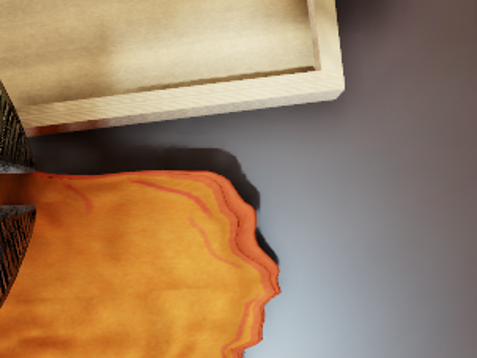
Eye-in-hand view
### From the fingertips, how far forward (along the gripper axis) is the wooden tray wall at 287,84? Reply in plain English.
I'd say 1.1 in.

### Before grasping the wooden tray wall at 287,84, does the gripper need to go left?
no

### If I want the jaws centered on the wooden tray wall at 287,84 vertically in the wrist view, how far up or down do I go? Reply in plain English.
You need 1.6 in up.

